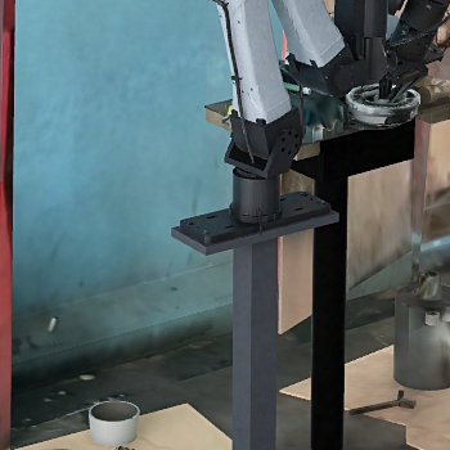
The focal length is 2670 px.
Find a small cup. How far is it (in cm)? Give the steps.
Pixel: (120, 419)
Edges: (90, 423), (138, 423)
Size in pixels = 138 - 90 = 48 px
True size ≈ 7.4 cm
Depth = focal length × true size / size in pixels = 2670 × 7.4 / 48 = 411.6 cm
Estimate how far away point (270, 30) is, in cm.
339.1
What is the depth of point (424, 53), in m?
3.813
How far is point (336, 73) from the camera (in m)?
3.476
